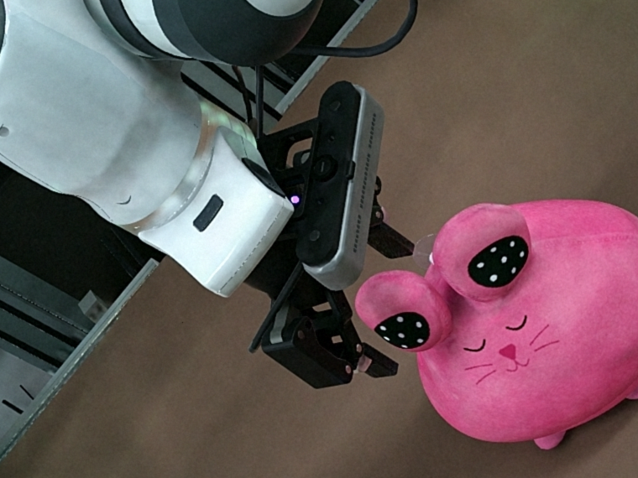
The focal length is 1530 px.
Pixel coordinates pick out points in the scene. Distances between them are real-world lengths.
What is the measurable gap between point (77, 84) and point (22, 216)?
5.009 ft

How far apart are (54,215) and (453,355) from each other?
1372 millimetres

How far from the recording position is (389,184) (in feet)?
4.378

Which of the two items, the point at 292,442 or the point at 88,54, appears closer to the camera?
the point at 88,54

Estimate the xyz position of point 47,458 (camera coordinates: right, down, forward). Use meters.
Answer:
(-0.262, 0.212, 1.478)

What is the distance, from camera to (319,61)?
1.490m

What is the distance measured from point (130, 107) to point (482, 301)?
295mm

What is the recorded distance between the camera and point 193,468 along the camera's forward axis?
1.332m

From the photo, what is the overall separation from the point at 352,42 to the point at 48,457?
1.625ft

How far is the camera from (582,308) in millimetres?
994

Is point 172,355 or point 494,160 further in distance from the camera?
point 172,355

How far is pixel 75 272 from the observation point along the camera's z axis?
7.753 feet

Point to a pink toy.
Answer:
(530, 298)

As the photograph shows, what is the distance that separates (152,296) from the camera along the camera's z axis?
148.3cm

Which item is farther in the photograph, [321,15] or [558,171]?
[321,15]

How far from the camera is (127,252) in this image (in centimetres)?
238.8

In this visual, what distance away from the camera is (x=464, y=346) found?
1.012 meters

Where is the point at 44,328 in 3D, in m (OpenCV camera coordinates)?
(-0.406, 0.133, 2.270)
